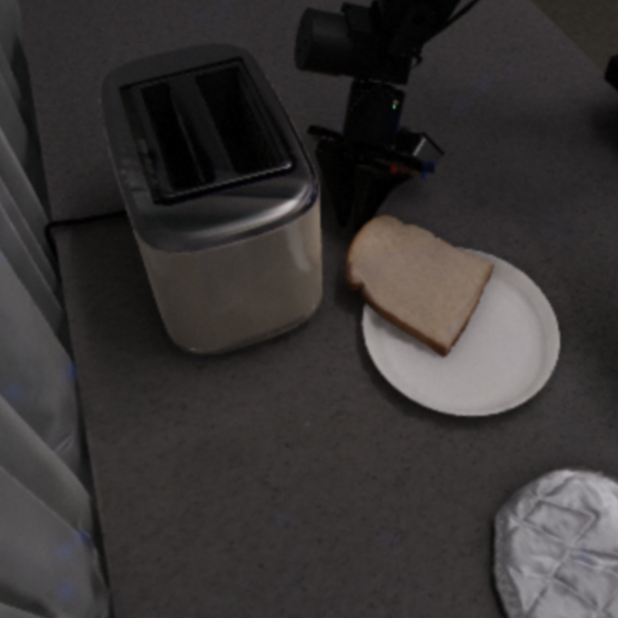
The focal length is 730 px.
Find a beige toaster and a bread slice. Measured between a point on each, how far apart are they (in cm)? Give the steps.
Beige toaster: pixel (236, 190), depth ≈ 59.7 cm
Bread slice: pixel (414, 293), depth ≈ 71.3 cm
Gap in the image plane ≈ 18.7 cm
Depth gap = 71.3 - 59.7 = 11.6 cm
Total distance = sqrt(gap in the image plane^2 + depth gap^2) = sqrt(18.7^2 + 11.6^2) = 22.0 cm
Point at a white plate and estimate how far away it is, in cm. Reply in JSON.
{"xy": [500, 326], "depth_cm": 72.0}
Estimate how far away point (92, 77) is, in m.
0.99
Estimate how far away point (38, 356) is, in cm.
57.0
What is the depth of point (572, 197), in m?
0.84
